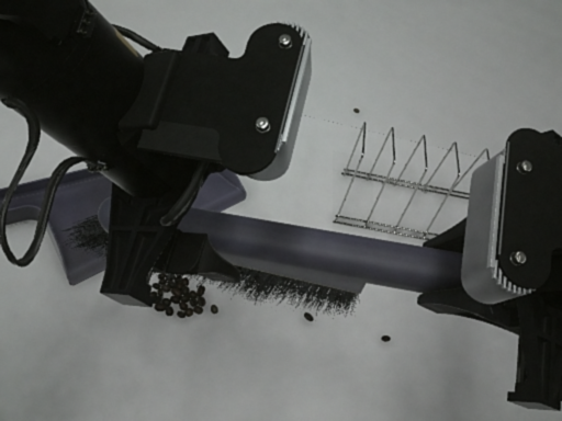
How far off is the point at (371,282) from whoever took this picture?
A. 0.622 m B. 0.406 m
B.
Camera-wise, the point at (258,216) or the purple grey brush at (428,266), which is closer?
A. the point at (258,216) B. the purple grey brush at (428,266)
B.
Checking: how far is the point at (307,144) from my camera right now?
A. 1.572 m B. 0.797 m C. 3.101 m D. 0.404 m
B.
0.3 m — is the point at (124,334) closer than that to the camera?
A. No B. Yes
A.
